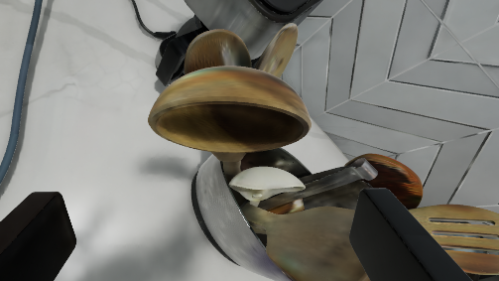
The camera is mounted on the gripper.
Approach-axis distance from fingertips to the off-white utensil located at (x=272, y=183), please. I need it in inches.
about 5 in
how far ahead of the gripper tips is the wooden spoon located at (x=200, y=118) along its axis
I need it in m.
about 0.06 m
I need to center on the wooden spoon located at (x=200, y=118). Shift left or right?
left
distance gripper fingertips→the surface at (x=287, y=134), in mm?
about 59 mm
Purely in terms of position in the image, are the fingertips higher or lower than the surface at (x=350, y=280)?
higher
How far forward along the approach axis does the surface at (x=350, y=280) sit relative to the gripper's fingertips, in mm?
about 7 mm
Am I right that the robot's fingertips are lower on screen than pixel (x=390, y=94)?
yes
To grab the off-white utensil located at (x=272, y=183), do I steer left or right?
right
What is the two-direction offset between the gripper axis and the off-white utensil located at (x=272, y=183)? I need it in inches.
right: 2 in / down: 4 in
